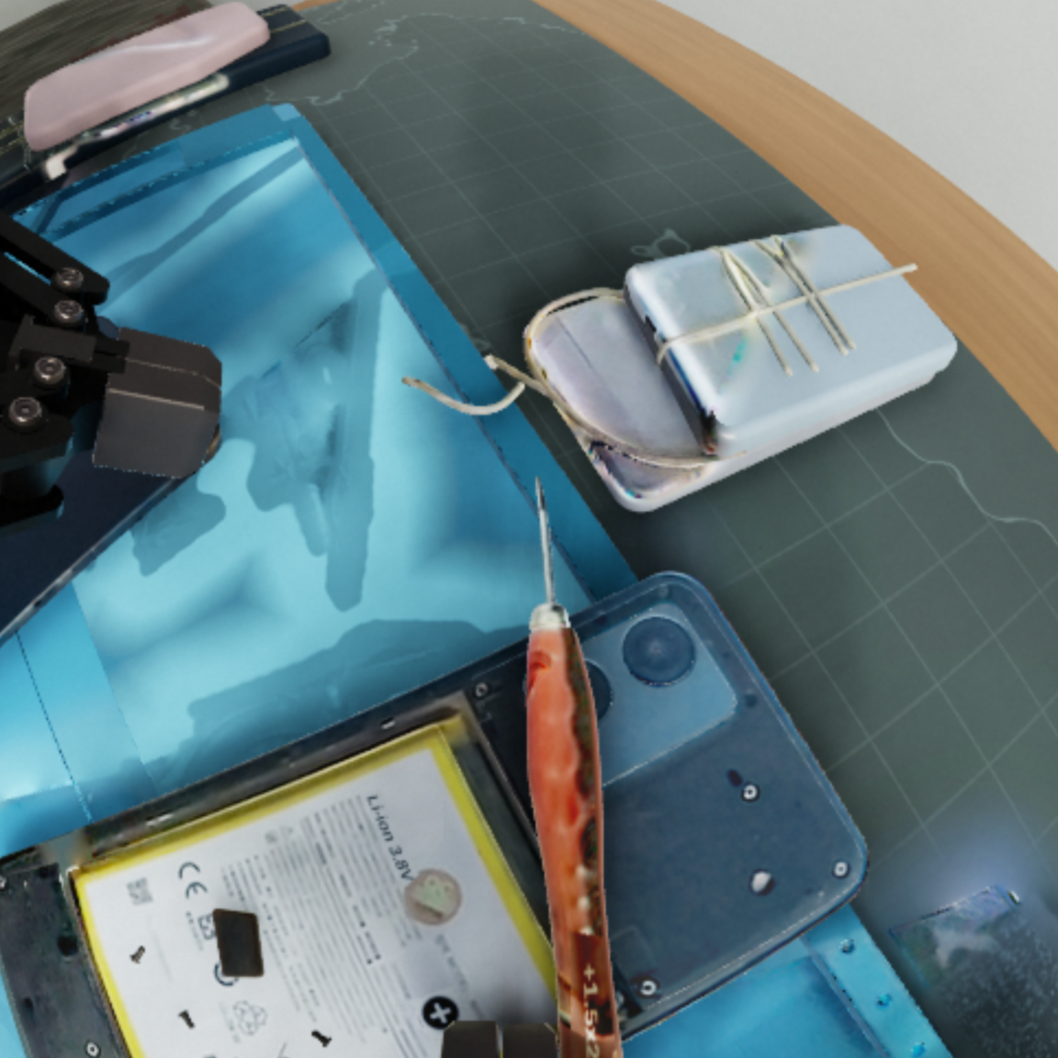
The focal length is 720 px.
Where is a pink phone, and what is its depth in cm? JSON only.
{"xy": [163, 60], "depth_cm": 25.5}
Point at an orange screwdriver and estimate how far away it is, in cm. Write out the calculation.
Location: (556, 648)
Edges: (533, 804), (601, 798)
Size in the image = √((601 − 533)² + (804 − 798)²) = 68 px
Actual size ≈ 1.1 cm
Depth = focal length × actual size / size in the image = 720 × 1.1 / 68 = 11.6 cm
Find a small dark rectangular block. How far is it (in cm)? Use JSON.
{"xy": [244, 953], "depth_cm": 10.5}
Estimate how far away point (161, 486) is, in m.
0.16
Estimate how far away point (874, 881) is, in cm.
12.4
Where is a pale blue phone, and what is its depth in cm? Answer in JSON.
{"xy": [795, 306], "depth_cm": 17.6}
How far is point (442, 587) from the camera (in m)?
0.15
